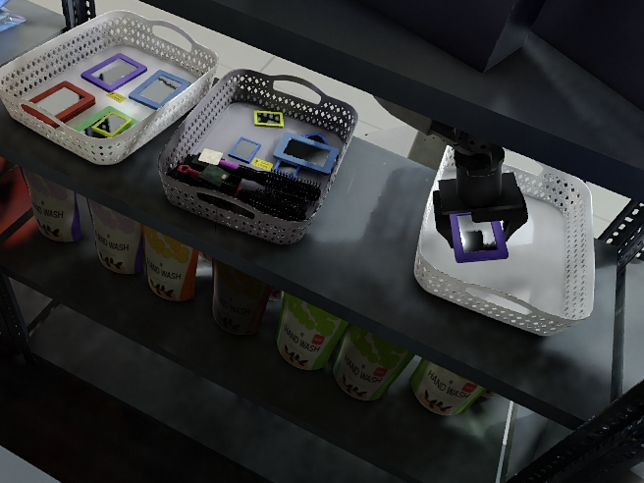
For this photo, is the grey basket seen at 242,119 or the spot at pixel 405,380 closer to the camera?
The grey basket seen at 242,119
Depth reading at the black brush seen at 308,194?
91.5 cm
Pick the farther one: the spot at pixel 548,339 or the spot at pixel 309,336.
The spot at pixel 309,336
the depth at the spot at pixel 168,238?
109.9 cm
